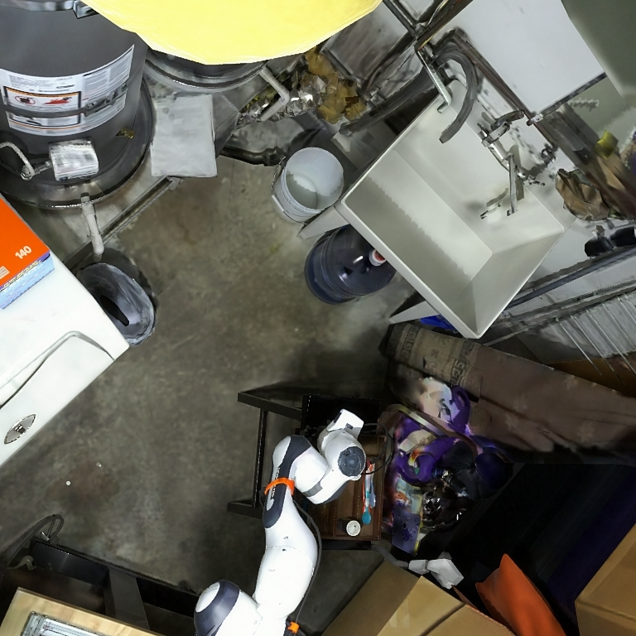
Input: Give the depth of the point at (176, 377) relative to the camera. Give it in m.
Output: About 2.78 m.
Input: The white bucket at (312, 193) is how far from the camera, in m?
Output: About 3.02 m.
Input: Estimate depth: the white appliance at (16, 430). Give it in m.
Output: About 1.81 m.
